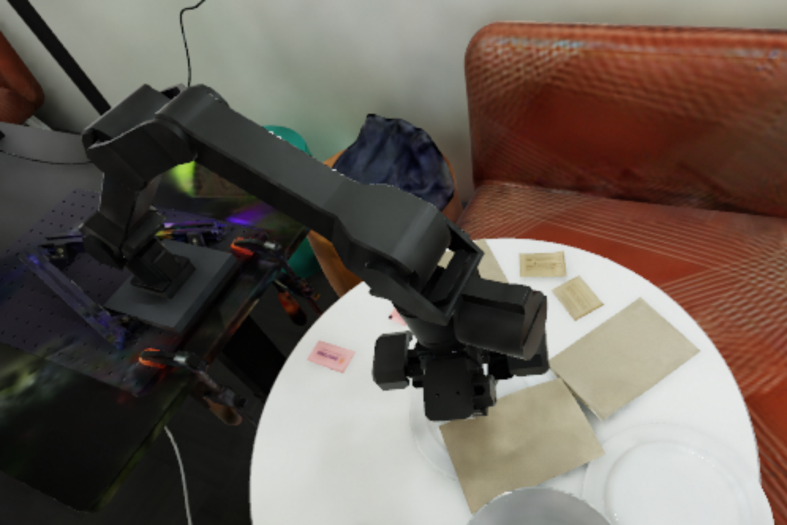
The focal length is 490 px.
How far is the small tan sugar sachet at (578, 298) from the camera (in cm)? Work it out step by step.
Real size ≈ 5.8 cm
Edges: (565, 282), (589, 313)
Apparent size = sqrt((589 - 565)^2 + (313 - 282)^2) = 39 px
Distance = focal length * real size / apparent size = 490 * 5.8 / 39 = 72.9 cm
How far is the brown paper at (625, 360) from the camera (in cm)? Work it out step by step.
Real size ≈ 10.6 cm
Edges: (600, 324), (646, 390)
Apparent size = sqrt((646 - 600)^2 + (390 - 324)^2) = 80 px
Distance = focal length * real size / apparent size = 490 * 10.6 / 80 = 64.9 cm
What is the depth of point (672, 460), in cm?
53.1
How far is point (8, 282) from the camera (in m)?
0.796
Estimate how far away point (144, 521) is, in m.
1.324
